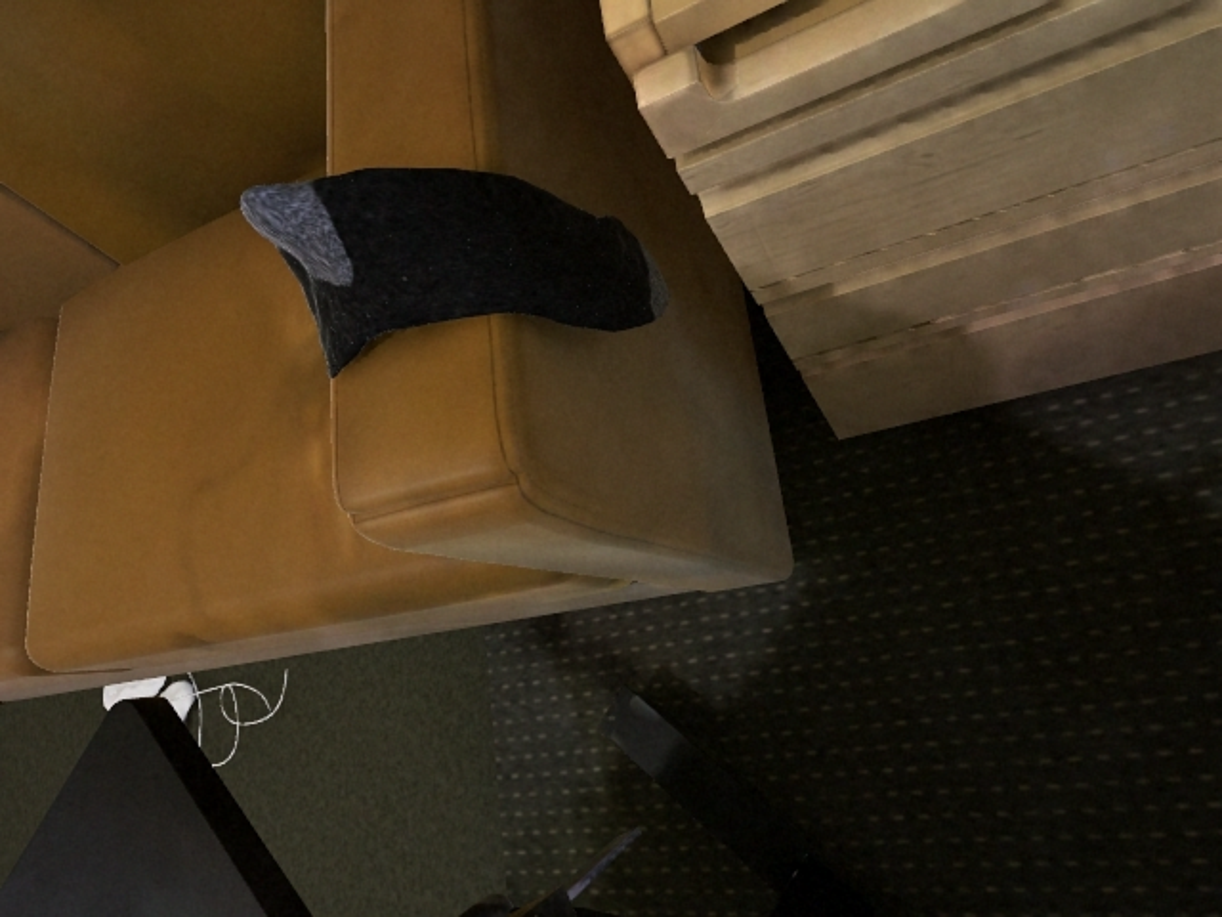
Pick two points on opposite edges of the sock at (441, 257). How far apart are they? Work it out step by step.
Actual span ~ 16.5 cm
Edge pixels: (300, 281), (624, 227)
Span in the image = sqrt((624 - 300)**2 + (281 - 227)**2) = 328 px
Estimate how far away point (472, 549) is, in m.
0.369
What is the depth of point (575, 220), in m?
0.349
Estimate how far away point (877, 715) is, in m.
0.840
